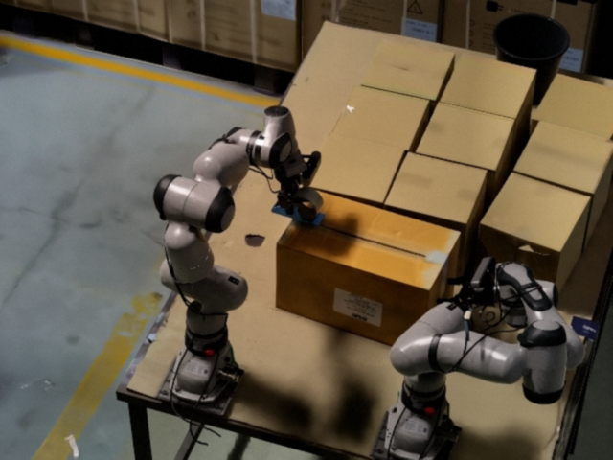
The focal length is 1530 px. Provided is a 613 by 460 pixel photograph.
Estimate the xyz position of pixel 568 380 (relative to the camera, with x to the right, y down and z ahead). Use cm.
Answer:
(75.8, 43.7, 442.1)

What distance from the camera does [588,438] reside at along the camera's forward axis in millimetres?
5424

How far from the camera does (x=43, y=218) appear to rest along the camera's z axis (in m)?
6.208

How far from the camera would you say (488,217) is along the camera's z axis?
179.44 inches

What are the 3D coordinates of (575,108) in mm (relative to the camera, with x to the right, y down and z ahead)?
(862, -389, 4903)

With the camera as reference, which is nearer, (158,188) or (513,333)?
(158,188)

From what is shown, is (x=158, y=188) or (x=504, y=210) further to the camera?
(x=504, y=210)

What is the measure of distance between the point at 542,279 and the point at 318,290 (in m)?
0.674

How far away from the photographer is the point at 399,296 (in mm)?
4360

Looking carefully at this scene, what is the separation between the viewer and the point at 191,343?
4.283m

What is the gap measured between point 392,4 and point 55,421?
214.8 cm

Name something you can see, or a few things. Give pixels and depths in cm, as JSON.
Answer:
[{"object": "brown carton", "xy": [580, 162], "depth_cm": 471.6}]

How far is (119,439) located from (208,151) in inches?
70.12

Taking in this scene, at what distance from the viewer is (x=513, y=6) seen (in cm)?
601.1

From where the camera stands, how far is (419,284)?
4309 mm

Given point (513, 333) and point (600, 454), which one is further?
point (600, 454)

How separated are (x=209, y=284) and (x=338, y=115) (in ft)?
4.335

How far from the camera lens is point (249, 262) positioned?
4.766m
